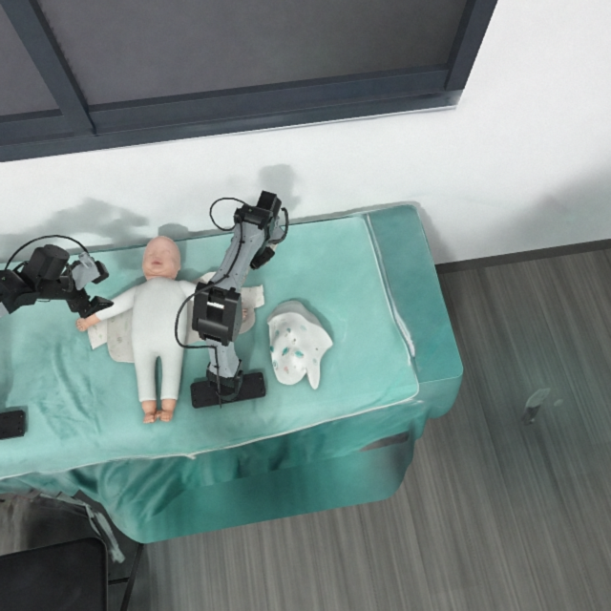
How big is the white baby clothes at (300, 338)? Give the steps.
Physical span ≈ 22.4 cm
Opposite edges: (297, 300), (304, 375)
Span in pixels = √((304 − 297)² + (375 − 300)²) = 75 px
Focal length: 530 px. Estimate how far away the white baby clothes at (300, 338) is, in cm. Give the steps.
Distance from the camera = focal length × physical span / span in pixels = 530 × 22.4 / 75 = 158.3 cm
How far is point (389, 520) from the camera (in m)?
1.99
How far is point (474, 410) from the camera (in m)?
2.15
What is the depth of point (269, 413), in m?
1.46
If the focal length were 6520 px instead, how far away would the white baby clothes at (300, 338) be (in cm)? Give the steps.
Distance from the camera = focal length × physical span / span in pixels = 6520 × 22.4 / 75 = 1947.3 cm
